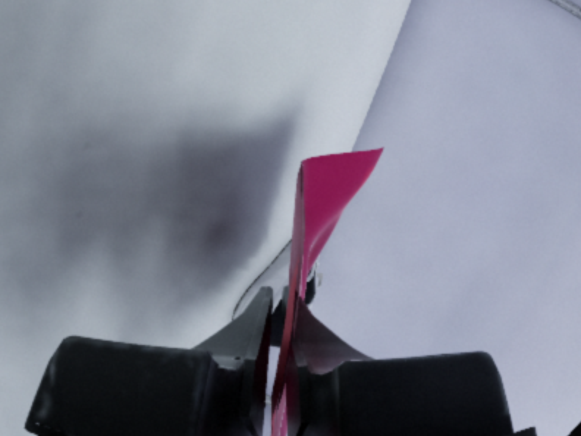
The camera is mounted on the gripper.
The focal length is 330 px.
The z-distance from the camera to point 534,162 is 53.9 cm.
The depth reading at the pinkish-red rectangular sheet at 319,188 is 23.0 cm.
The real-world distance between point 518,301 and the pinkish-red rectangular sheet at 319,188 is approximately 62.6 cm.
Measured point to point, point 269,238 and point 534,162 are 55.3 cm apart.
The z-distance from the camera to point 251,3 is 15.4 cm.
